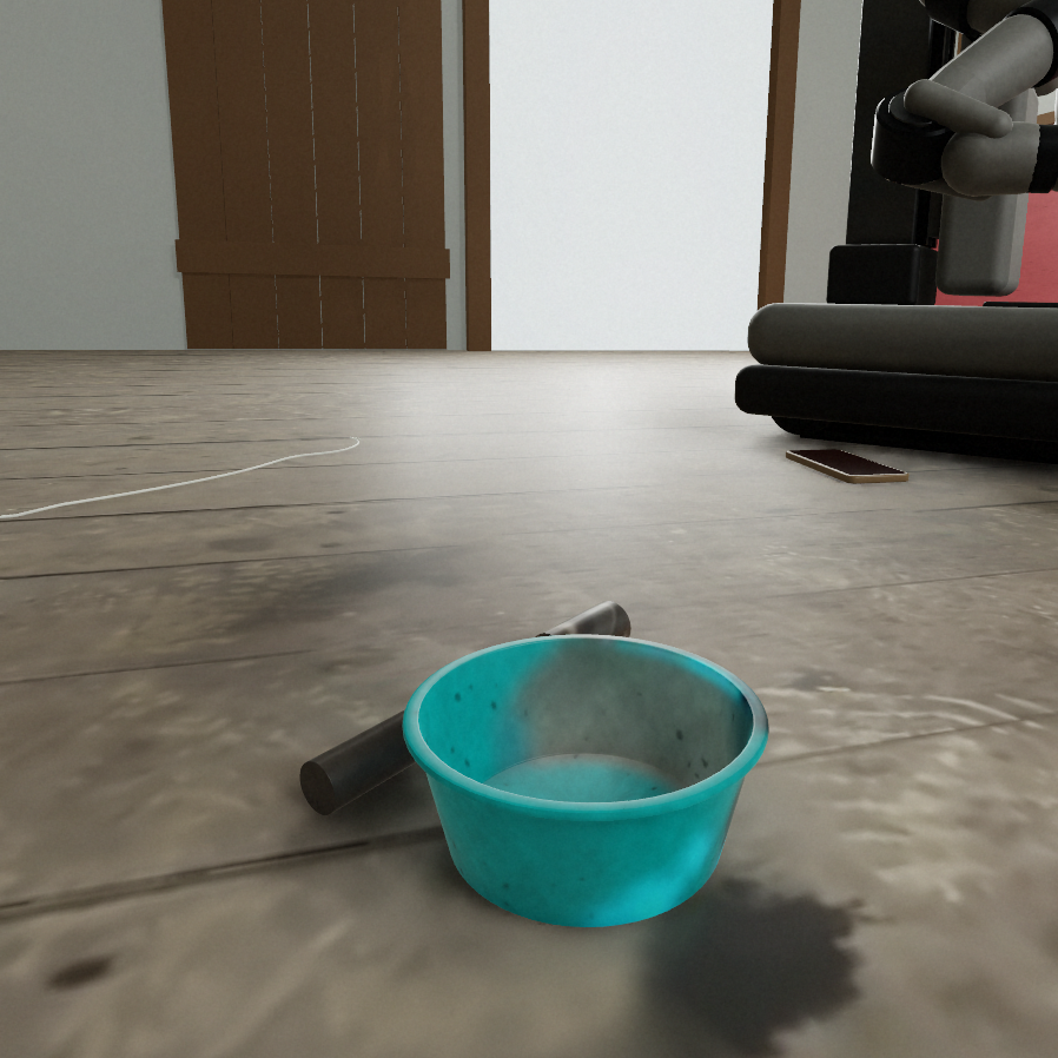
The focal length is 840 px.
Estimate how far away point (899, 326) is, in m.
1.053
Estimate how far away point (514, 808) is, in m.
0.242
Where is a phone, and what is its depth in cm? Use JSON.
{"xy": [841, 469], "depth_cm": 94.6}
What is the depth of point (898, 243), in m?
1.212
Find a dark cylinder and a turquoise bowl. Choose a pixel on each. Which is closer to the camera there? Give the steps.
Dark cylinder: at (357, 768), depth ≈ 31.8 cm
Turquoise bowl: at (577, 826), depth ≈ 24.5 cm
Depths: 24.5 < 31.8
Closer to the camera: turquoise bowl
